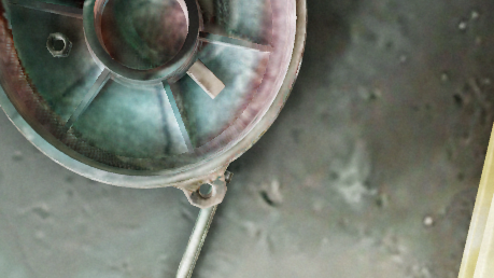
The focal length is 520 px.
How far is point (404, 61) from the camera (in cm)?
20.4
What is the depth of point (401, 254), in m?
0.22
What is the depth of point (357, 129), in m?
0.21
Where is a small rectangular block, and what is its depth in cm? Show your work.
Position in the image: (199, 71)
Edges: (192, 65), (219, 92)
Size in the image = √((219 − 192)² + (92 − 65)²) = 38 px
True size ≈ 1.4 cm
Distance = focal length × true size ÷ size in the image = 520 × 1.4 ÷ 38 = 19.2 cm
